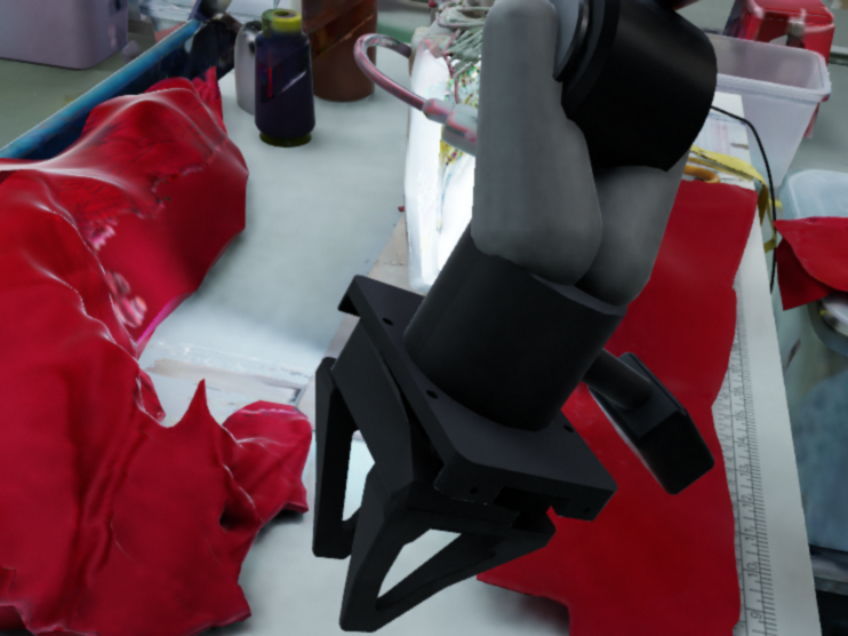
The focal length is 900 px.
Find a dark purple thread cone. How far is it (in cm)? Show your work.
Pixel: (289, 79)
Edges: (285, 9), (285, 147)
Size in the image = 147 - 9 = 138 px
Real size ≈ 11.8 cm
Distance from the camera = focal length · real size / size in the image = 900 · 11.8 / 138 = 77.0 cm
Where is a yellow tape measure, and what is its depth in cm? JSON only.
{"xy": [761, 199], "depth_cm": 86.9}
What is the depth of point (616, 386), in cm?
31.6
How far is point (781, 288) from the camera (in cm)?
94.8
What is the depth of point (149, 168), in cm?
62.4
